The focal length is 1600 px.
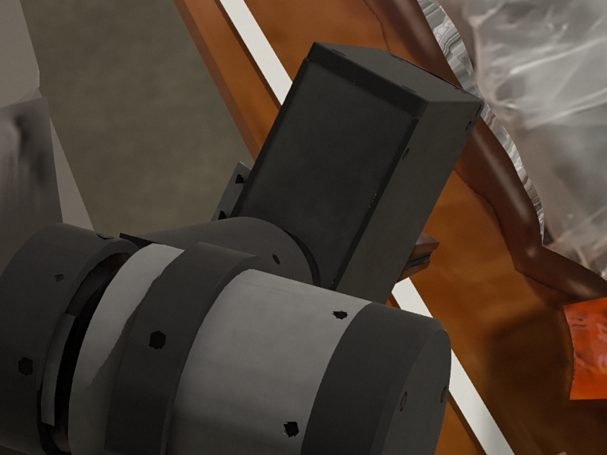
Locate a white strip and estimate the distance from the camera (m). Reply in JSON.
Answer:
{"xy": [253, 40], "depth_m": 0.791}

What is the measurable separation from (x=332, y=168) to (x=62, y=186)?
683 millimetres

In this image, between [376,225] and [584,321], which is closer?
[376,225]

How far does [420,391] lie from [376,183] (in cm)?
16.0

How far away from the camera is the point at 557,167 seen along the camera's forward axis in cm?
72.7

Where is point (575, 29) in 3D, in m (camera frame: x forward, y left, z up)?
(0.726, -0.124, 0.090)

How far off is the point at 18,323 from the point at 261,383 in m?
0.061

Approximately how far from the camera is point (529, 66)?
0.736 metres

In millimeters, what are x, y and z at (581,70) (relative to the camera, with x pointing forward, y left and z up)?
(725, -126, 71)

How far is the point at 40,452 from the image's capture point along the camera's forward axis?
15.03 inches

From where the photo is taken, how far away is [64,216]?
1205mm

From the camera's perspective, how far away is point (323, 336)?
35.4cm

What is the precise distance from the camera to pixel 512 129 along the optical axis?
736 mm

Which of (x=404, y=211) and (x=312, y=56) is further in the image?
(x=404, y=211)

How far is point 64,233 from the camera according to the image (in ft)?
1.272

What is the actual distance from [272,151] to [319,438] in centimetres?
19.4

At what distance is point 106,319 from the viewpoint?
36.4 cm

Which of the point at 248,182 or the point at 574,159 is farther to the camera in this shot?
the point at 574,159
